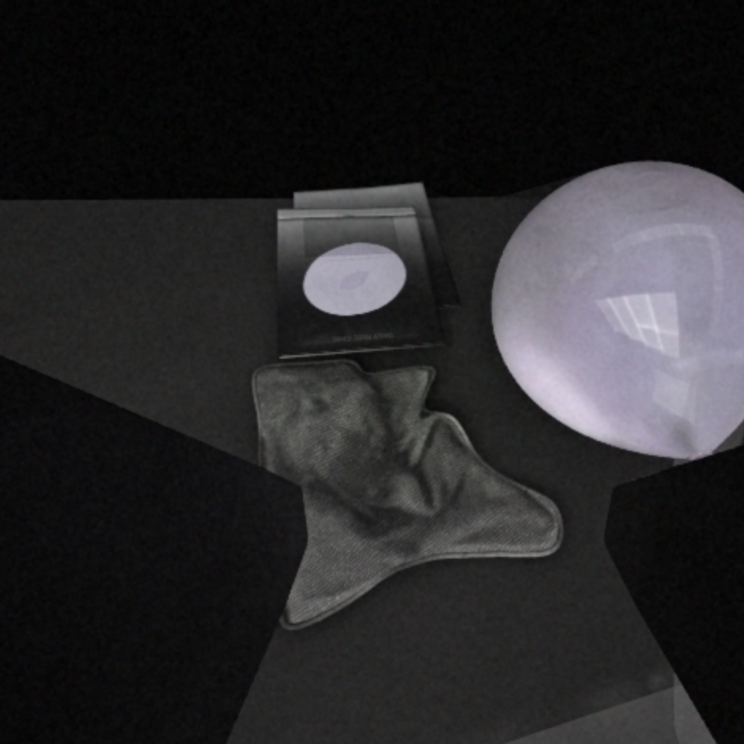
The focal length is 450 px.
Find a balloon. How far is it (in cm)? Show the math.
Location: (638, 286)
Endpoints: (579, 431), (708, 173)
Apparent span = sqrt((708 - 579)**2 + (431 - 173)**2) = 288 px
Physical span ~ 15.1 cm
Distance = focal length * physical span / apparent span = 450 * 15.1 / 288 = 23.6 cm
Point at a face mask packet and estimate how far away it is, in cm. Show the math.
Location: (340, 264)
Endpoints: (277, 289), (429, 277)
Apparent span = sqrt((429 - 277)**2 + (289 - 277)**2) = 152 px
Physical span ~ 12.5 cm
Distance = focal length * physical span / apparent span = 450 * 12.5 / 152 = 37.0 cm
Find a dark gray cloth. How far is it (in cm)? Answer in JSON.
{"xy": [354, 481], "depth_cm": 28.4}
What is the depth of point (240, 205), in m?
0.43
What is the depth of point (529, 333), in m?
0.25
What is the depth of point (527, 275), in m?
0.25
